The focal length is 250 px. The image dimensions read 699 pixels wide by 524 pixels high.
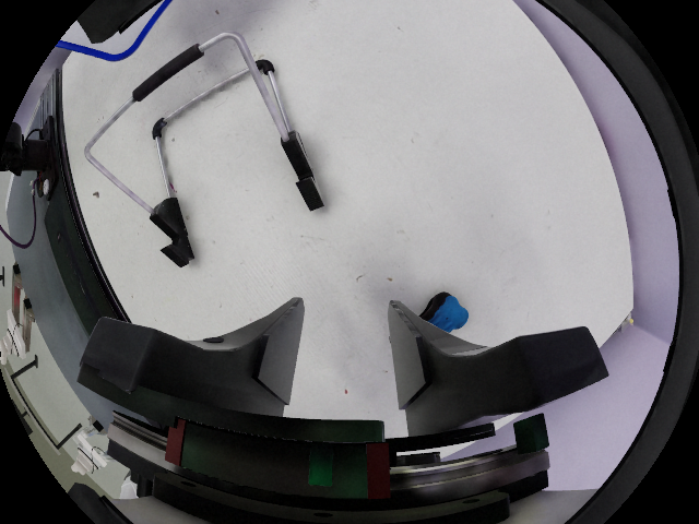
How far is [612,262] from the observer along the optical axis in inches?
8.78

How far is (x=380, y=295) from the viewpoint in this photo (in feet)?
0.784

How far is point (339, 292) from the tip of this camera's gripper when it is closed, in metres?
0.095

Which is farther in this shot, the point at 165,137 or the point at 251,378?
the point at 165,137

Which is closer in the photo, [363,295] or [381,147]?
[381,147]

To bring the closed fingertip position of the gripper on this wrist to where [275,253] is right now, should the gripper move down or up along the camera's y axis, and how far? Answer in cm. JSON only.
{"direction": "up", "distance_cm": 2.8}

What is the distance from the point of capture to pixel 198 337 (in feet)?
0.844

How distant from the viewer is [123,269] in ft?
0.798

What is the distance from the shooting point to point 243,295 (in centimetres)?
24.3

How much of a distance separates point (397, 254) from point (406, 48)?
216 millimetres

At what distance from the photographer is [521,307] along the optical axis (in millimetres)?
239

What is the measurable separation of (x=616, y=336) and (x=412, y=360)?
1.744 ft

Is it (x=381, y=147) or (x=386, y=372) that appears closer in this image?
(x=381, y=147)

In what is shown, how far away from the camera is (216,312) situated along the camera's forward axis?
24.9 cm

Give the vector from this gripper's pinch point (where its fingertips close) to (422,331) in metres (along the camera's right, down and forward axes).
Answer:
(0.030, 0.007, -0.052)

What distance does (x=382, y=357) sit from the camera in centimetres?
25.3

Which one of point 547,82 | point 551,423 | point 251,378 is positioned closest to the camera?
point 251,378

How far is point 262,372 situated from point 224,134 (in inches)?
9.18

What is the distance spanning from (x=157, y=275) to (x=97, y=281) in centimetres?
16.3

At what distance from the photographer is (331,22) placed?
0.593 feet

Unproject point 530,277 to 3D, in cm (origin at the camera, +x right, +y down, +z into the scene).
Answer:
(20.2, 1.8, 23.1)

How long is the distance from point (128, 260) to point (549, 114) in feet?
1.815

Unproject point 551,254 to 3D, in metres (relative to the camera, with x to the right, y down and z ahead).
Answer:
(0.232, -0.008, 0.225)

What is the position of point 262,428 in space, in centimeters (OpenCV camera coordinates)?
(-1.1, 2.1, 2.6)

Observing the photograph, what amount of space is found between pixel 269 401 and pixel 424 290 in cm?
18.4

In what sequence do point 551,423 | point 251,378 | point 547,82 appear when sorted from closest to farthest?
point 251,378 < point 547,82 < point 551,423

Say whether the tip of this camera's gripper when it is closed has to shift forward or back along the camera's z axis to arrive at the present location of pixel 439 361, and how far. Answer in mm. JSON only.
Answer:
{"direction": "back", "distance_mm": 76}
